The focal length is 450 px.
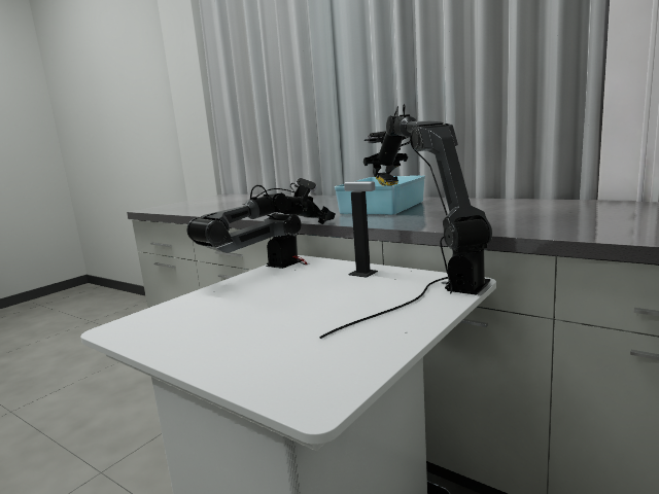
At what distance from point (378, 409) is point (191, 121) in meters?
2.27

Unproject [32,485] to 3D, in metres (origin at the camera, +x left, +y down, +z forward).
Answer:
(1.067, 0.856, 1.630)

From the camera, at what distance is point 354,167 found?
2096 mm

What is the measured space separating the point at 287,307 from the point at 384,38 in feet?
4.46

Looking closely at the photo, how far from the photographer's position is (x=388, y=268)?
1292mm

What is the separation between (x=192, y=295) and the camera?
118.7cm

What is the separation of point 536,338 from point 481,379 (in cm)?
21.0

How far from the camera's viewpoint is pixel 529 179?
1680 mm

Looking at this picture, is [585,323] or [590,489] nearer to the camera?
[585,323]

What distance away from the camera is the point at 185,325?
0.99m

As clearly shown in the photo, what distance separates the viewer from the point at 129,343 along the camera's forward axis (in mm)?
920

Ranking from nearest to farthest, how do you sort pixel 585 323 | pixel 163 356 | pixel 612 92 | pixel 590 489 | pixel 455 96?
pixel 163 356
pixel 585 323
pixel 590 489
pixel 612 92
pixel 455 96

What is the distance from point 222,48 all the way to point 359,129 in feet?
3.23

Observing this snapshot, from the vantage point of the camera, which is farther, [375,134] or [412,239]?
[375,134]

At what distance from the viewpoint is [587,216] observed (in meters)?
1.27

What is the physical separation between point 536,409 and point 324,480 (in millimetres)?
656

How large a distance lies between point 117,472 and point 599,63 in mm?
2162

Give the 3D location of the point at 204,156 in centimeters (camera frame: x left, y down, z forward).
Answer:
(75.2, -54.1, 272.7)

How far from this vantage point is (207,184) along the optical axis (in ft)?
9.09

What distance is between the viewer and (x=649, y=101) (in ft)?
4.45

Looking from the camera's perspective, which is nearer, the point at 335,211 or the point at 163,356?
the point at 163,356

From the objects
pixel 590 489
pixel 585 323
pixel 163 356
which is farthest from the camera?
pixel 590 489

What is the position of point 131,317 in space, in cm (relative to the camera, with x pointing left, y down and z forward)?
(46.5, 16.6, 106.5)
